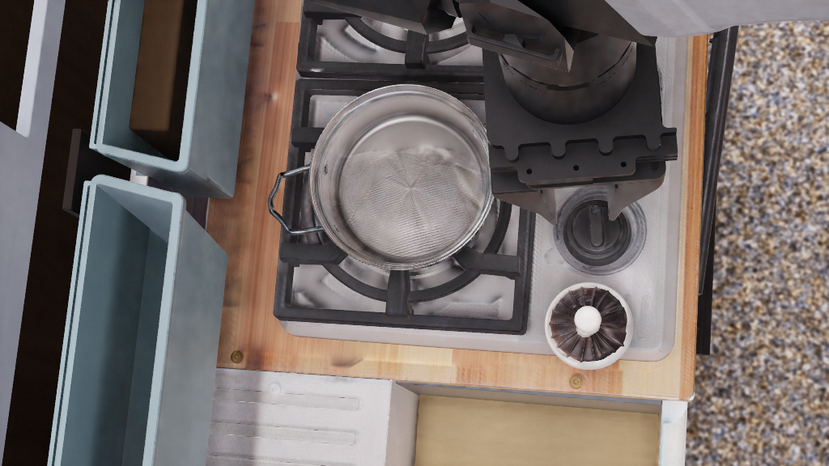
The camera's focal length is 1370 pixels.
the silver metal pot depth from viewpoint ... 0.74 metres.
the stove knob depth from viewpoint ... 0.72 metres.
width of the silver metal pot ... 0.10 metres.
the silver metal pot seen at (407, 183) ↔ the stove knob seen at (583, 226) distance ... 0.10 metres.
